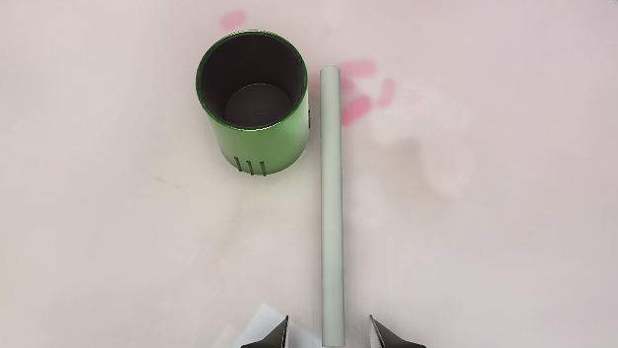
(1) What is the distance between the camera and the pale grey-green stick at column 333, row 113?
1. 22.9 cm 2. 49.9 cm
Solution: 1
(2) What is the distance between the camera and the green cylindrical container at column 243, row 72?
1. 37.8 cm 2. 21.6 cm 3. 66.3 cm 4. 12.3 cm
Solution: 2
(3) What is the distance between the camera and point column 255, row 148?
1. 20.2 cm 2. 12.2 cm
Solution: 1
(4) What is the distance between the camera and point column 237, row 123?
1. 5.7 cm 2. 11.2 cm 3. 21.9 cm 4. 2.9 cm
Solution: 3
(5) What is the distance between the camera and point column 220, row 124?
1. 39.1 cm 2. 18.9 cm
Solution: 2
(6) What is the distance between the camera and point column 294, row 151?
1. 38.3 cm 2. 115.7 cm 3. 22.1 cm 4. 66.6 cm
Solution: 3
(7) What's the distance from my viewpoint to point column 337, row 324?
1. 213.7 cm 2. 20.6 cm 3. 44.9 cm 4. 98.0 cm
Solution: 2
